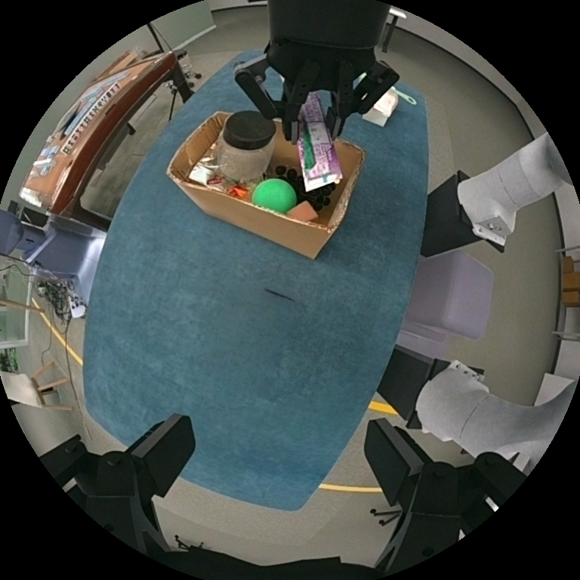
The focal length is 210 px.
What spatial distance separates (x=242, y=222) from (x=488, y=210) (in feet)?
1.759

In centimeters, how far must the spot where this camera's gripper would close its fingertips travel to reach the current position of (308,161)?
22.5

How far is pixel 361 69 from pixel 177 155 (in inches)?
9.81

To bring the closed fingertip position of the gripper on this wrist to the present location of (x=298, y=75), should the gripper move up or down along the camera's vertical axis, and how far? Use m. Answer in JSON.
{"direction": "up", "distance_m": 0.220}

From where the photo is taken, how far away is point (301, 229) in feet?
0.758

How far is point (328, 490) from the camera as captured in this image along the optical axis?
104.7 centimetres

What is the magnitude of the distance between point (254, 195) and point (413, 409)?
519mm

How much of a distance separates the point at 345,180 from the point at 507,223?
442 millimetres

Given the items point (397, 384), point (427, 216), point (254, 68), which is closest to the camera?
point (254, 68)

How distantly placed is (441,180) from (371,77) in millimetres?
1676

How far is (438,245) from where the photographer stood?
558mm

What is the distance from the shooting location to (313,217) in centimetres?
26.1

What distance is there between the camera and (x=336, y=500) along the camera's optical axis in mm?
1040

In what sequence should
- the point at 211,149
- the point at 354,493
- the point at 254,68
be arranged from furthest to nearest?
the point at 354,493 → the point at 211,149 → the point at 254,68

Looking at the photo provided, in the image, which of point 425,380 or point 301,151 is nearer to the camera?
point 301,151

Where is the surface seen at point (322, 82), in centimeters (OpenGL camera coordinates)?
(2.5, 16.1, -10.3)

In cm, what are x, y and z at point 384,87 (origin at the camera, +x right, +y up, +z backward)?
(8.1, 17.3, -10.4)

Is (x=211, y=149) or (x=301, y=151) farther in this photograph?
(x=211, y=149)

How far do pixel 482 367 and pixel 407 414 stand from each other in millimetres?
1533

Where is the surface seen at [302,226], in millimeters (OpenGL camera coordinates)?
(13, 69, -218)

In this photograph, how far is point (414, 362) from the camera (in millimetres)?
410

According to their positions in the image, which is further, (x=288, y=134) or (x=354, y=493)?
(x=354, y=493)

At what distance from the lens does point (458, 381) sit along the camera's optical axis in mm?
291

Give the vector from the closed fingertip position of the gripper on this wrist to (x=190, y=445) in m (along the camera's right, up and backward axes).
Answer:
(-0.041, -0.005, 0.010)

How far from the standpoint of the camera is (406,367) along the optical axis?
436mm

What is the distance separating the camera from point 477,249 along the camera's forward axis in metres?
1.137

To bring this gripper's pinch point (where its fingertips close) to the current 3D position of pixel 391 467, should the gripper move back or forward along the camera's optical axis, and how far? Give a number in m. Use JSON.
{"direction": "back", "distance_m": 0.032}
